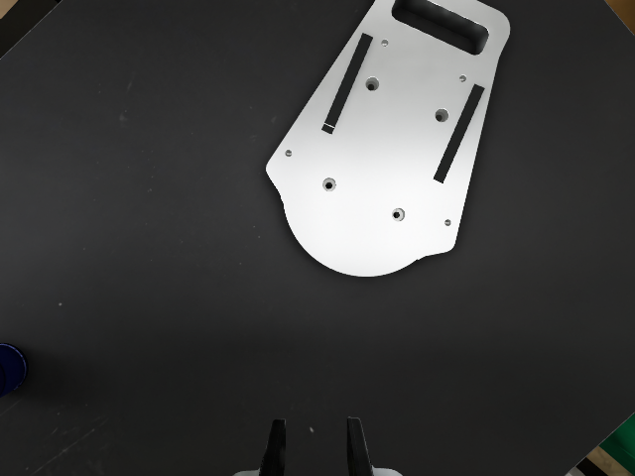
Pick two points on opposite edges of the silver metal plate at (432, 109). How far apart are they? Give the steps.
Physical size ≈ 16.6 cm
Edge pixels: (303, 109), (476, 154)
Apparent size = √((476 - 303)² + (154 - 109)²) = 179 px
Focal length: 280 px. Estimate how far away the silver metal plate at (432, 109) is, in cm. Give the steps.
Distance = focal length × physical size / apparent size = 280 × 16.6 / 179 = 26.0 cm
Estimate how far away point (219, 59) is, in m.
0.27
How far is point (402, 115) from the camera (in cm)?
25.8
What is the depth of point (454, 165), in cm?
26.1
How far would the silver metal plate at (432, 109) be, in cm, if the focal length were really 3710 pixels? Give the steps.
Distance = focal length × physical size / apparent size = 3710 × 16.6 / 179 = 344.1 cm
